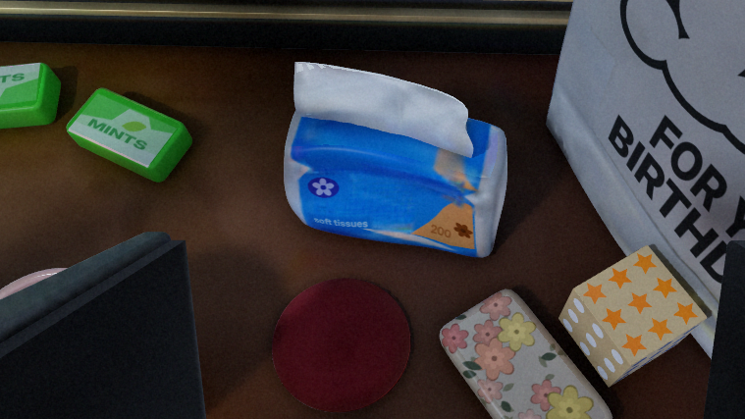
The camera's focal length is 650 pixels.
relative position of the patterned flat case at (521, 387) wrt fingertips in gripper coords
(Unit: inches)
1.9 right, 5.7 down, 10.8 forward

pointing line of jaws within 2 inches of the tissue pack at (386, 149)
Yes.

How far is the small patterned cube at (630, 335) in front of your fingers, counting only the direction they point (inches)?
10.3

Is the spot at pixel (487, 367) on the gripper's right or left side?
right

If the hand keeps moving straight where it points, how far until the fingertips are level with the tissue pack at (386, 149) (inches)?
12.0

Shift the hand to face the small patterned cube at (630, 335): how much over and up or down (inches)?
4.2 right, 4.1 down

